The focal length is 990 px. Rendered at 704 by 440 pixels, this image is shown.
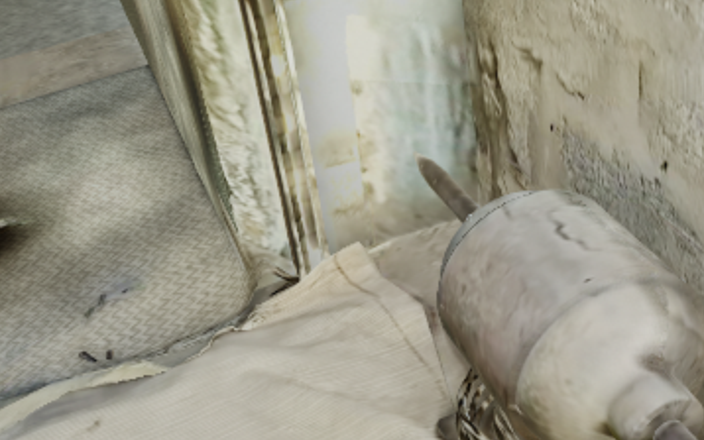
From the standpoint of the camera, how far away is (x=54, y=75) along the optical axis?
6.282 feet

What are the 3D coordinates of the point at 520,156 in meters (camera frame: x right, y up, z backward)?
(0.175, 0.065, -1.060)

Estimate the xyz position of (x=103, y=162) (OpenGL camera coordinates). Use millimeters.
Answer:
(-391, 90, -1549)

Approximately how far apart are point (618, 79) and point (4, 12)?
6.018ft

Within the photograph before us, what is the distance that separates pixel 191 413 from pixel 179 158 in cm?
62.3

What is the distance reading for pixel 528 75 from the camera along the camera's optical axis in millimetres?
987

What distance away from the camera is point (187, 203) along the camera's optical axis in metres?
1.396

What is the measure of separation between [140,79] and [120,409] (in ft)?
3.086

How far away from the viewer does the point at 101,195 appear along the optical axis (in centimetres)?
145.5

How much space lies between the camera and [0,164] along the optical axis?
1599mm

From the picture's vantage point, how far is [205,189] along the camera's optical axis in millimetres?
1421

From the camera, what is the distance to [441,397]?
36.87 inches

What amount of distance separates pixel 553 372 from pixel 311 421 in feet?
1.077

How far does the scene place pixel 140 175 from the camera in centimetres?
149.0
